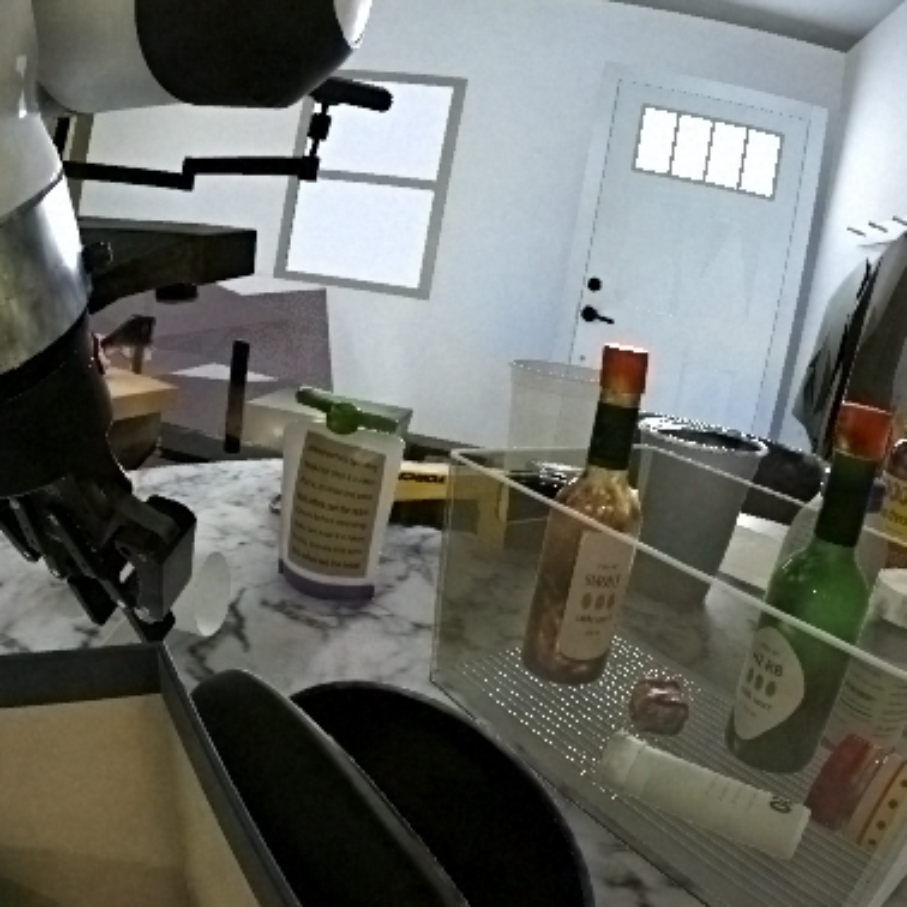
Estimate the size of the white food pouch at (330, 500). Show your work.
True span: about 12.4 cm
Endpoints: (311, 597), (351, 403)
Span in the image = sqrt((351 - 311)^2 + (597 - 403)^2) = 198 px
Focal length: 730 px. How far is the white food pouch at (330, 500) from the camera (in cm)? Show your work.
Depth = focal length * true span / span in the image = 730 * 12.4 / 198 = 45.7 cm
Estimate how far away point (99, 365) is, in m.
0.242
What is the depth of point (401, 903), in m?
0.149
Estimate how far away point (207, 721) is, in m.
0.197
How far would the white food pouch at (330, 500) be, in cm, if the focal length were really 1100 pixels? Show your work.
Depth = focal length * true span / span in the image = 1100 * 12.4 / 198 = 68.9 cm
